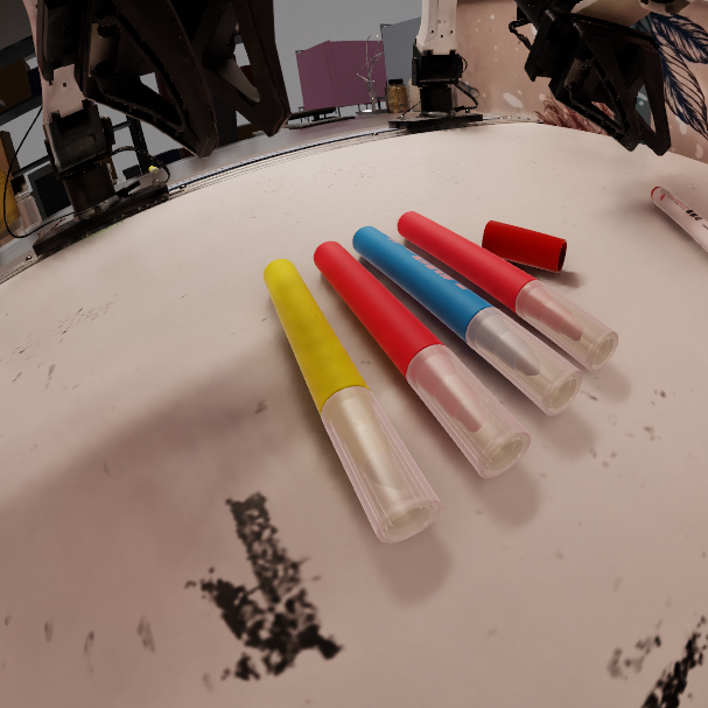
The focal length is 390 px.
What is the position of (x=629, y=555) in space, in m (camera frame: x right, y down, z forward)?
(0.060, 0.045, 0.062)

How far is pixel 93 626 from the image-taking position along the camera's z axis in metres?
0.062

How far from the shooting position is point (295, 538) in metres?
0.081

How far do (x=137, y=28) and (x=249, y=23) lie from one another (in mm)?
43

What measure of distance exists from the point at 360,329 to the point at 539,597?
0.106m

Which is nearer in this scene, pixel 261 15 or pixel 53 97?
pixel 261 15

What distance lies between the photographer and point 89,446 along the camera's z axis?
11.1 centimetres

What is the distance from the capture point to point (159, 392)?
0.130 m

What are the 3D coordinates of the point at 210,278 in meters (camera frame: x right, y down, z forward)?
(-0.080, -0.042, 0.202)

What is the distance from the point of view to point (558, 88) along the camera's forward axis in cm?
20.7

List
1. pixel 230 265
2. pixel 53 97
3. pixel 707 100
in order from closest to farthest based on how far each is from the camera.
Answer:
pixel 230 265 → pixel 53 97 → pixel 707 100

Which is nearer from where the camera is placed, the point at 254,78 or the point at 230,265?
the point at 254,78

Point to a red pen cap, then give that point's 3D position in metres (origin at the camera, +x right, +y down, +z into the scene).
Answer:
(505,239), at (0.069, -0.052, 0.161)

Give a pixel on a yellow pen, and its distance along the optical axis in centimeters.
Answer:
[327,355], 10.7 centimeters

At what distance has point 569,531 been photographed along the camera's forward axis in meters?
0.071

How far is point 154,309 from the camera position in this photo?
18.4cm

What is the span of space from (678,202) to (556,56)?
0.133 m

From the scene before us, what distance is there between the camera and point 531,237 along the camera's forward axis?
0.154 meters

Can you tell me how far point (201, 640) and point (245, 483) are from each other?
43mm

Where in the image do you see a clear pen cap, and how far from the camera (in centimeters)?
[520, 347], 9.9 centimeters
